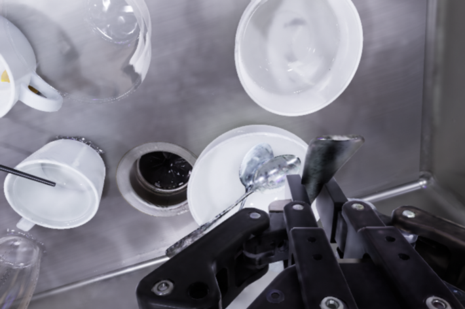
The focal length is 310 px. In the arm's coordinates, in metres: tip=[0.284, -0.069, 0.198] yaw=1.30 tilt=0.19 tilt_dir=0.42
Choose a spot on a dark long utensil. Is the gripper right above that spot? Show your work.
Dark long utensil: at (21, 174)
Going straight down, the gripper lands at: (255, 87)
Gap right in the picture ≈ -0.240 m
Gap up in the picture ≈ -0.054 m
Picture right, in the arm's axes = (cos(yaw), sin(yaw)) = (cos(1.30), sin(1.30)) = (0.267, 0.964)
Picture up, in the arm's axes = (-sin(yaw), cos(yaw)) = (-0.964, 0.267)
Move = gap right * picture right + gap up * picture up = -0.240 * (0.267, 0.964) + (-0.054) * (-0.964, 0.267) = (-0.012, -0.246) m
Goal = tip + move = (0.284, -0.069) + (-0.012, -0.246) = (0.272, -0.315) m
Length of the move = sqrt((-0.012)^2 + (-0.246)^2) = 0.246 m
Lined up (within 0.02 m)? 0.246 >= 0.02, so no
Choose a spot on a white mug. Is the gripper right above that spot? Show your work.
White mug: at (86, 185)
Going straight down, the gripper lands at: (255, 87)
Gap right in the picture ≈ -0.190 m
Gap up in the picture ≈ -0.079 m
Picture right, in the arm's axes = (cos(yaw), sin(yaw)) = (cos(1.30), sin(1.30)) = (0.267, 0.964)
Picture up, in the arm's axes = (-sin(yaw), cos(yaw)) = (-0.964, 0.267)
Move = gap right * picture right + gap up * picture up = -0.190 * (0.267, 0.964) + (-0.079) * (-0.964, 0.267) = (0.025, -0.204) m
Goal = tip + move = (0.284, -0.069) + (0.025, -0.204) = (0.309, -0.273) m
Length of the move = sqrt(0.025^2 + (-0.204)^2) = 0.206 m
Lined up (within 0.02 m)? 0.206 >= 0.02, so no
